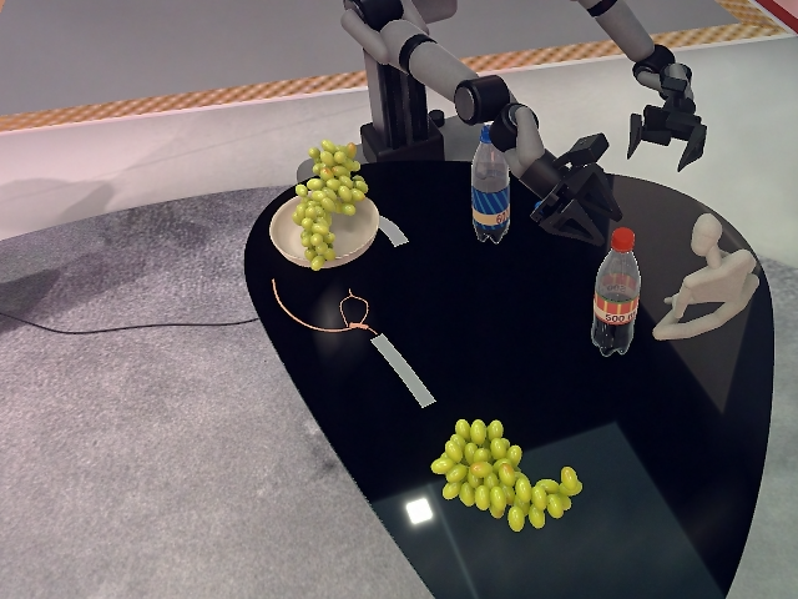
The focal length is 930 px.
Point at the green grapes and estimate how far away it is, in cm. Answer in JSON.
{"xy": [471, 459], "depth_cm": 124.1}
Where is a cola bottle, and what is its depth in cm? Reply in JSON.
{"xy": [484, 167], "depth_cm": 152.7}
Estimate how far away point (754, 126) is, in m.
2.43
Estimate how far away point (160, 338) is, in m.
2.08
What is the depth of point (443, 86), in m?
1.35
